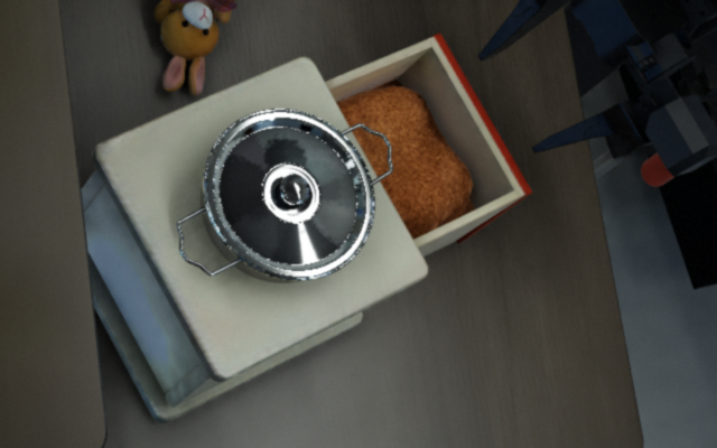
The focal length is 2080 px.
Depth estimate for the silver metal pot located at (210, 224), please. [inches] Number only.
45.0

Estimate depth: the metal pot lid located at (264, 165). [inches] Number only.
45.2

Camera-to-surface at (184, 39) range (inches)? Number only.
50.8

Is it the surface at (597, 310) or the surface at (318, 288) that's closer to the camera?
surface at (318, 288)

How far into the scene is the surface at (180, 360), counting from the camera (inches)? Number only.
46.6

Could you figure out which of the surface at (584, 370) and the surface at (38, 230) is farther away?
surface at (584, 370)

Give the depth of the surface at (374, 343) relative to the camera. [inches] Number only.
51.1

